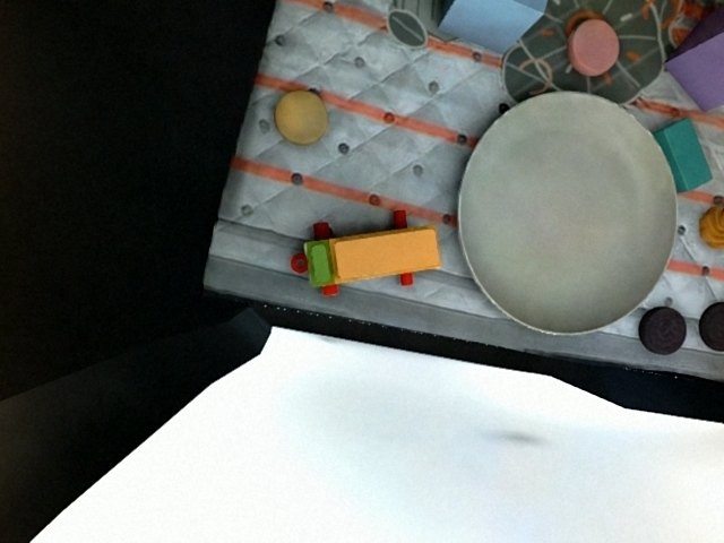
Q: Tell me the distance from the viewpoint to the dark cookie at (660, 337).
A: Close to 0.371 m.
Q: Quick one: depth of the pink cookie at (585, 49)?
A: I'd say 0.352 m.
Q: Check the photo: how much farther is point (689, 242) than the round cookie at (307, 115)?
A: Point (689, 242) is 0.069 m farther back.
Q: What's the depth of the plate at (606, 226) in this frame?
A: It's roughly 0.367 m from the lens.
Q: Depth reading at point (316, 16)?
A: Its depth is about 0.325 m.
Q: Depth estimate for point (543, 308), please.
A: About 0.358 m.
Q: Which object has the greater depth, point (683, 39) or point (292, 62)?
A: Point (683, 39) is deeper.
